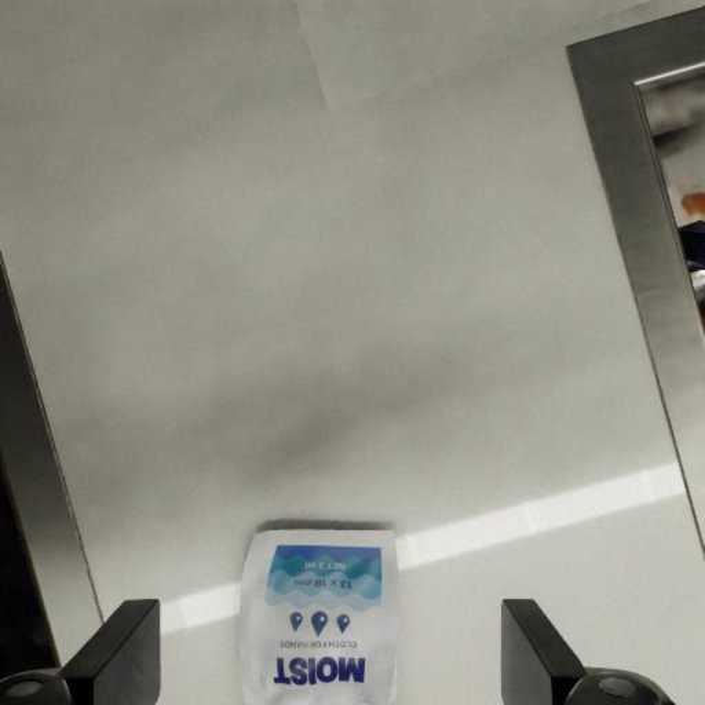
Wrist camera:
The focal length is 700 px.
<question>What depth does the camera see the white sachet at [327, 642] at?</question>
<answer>20.8 centimetres</answer>
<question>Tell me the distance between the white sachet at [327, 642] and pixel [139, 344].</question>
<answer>10.6 centimetres</answer>
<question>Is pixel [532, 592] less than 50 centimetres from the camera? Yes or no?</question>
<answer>Yes</answer>
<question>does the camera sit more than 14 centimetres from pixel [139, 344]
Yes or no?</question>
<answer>Yes</answer>
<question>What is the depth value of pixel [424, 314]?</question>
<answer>21.2 centimetres</answer>
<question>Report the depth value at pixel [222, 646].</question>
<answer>21.4 centimetres</answer>
